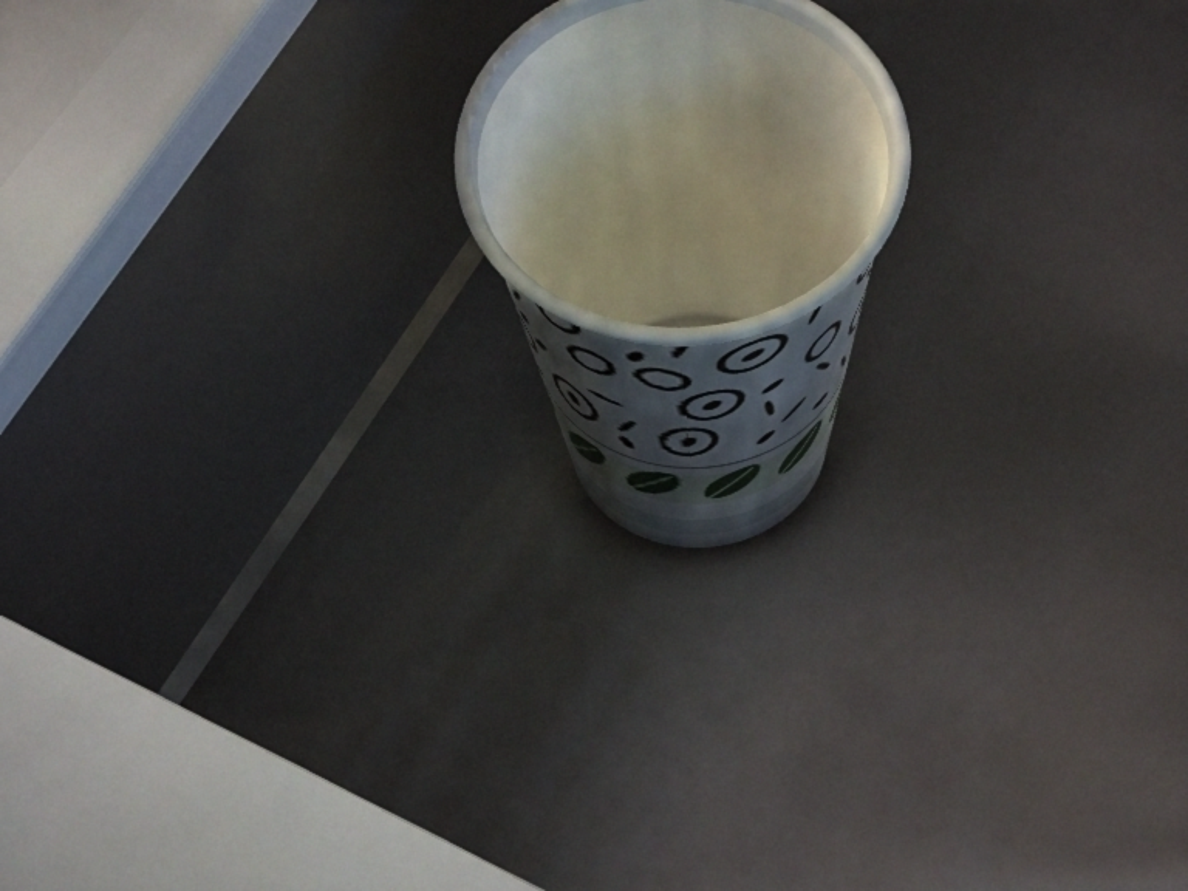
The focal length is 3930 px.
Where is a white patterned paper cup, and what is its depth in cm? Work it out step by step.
Position in the image: (743, 143)
Edges: (500, 273), (870, 273)
Size in the image = 870 − 500 = 370 px
True size ≈ 7.1 cm
Depth = focal length × true size / size in the image = 3930 × 7.1 / 370 = 75.4 cm
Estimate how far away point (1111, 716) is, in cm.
83.2
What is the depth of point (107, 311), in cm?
73.5
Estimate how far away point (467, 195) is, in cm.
76.7
